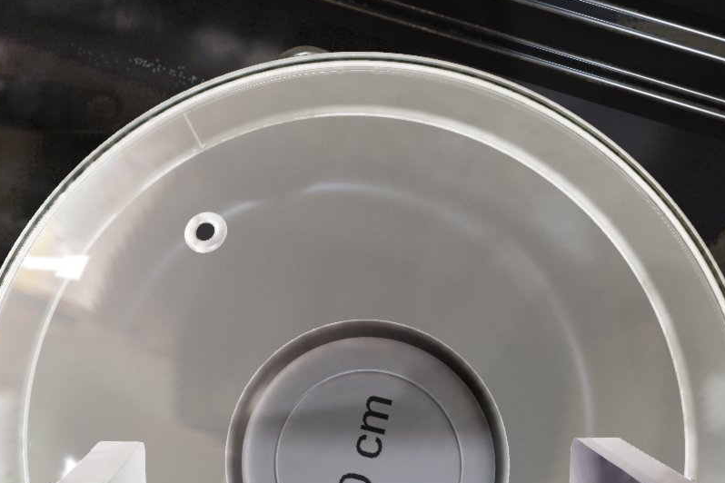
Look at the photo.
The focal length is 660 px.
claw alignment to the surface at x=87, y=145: Left: 4.1 in and up: 3.5 in.
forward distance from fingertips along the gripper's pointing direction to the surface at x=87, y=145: 6.9 in.
